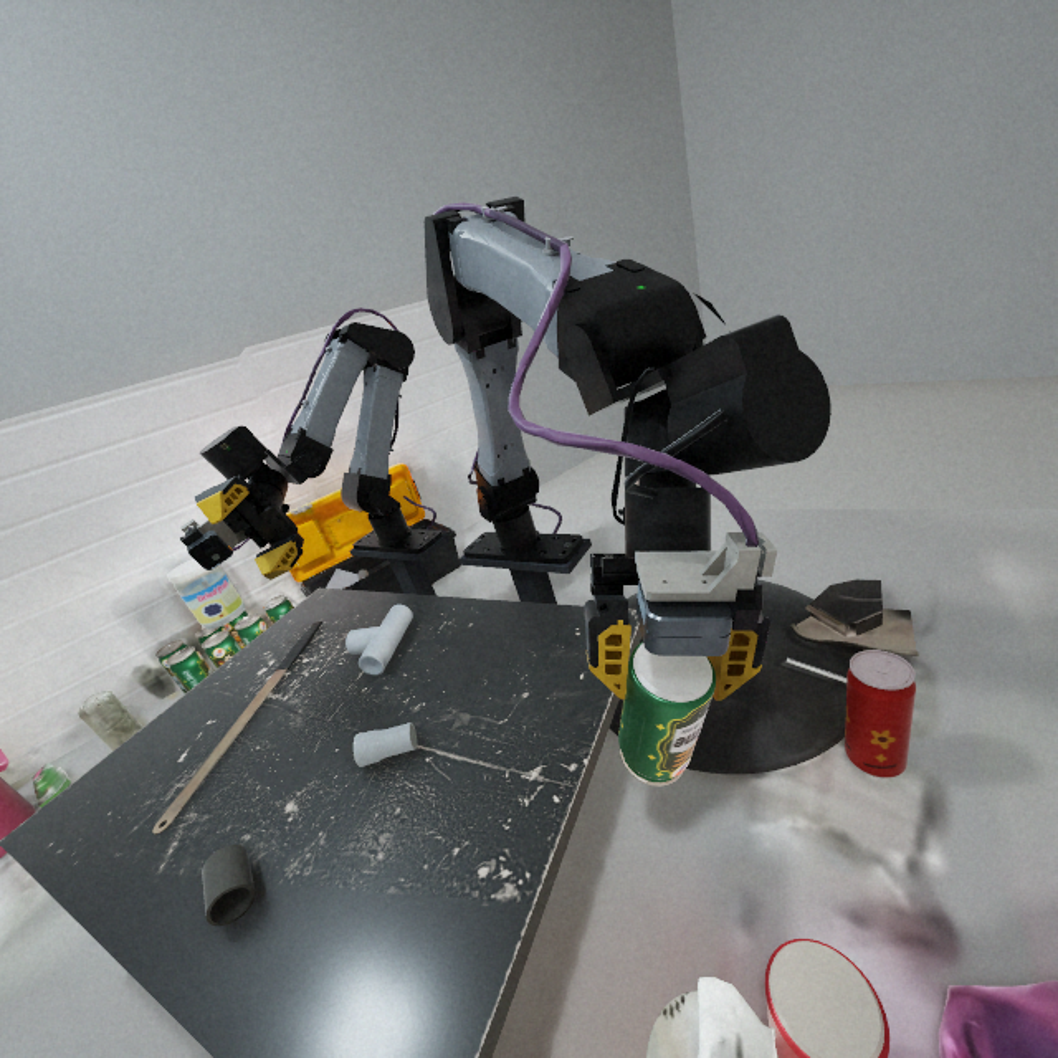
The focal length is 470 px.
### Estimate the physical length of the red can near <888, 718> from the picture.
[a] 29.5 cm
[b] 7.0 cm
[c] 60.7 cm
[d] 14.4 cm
d

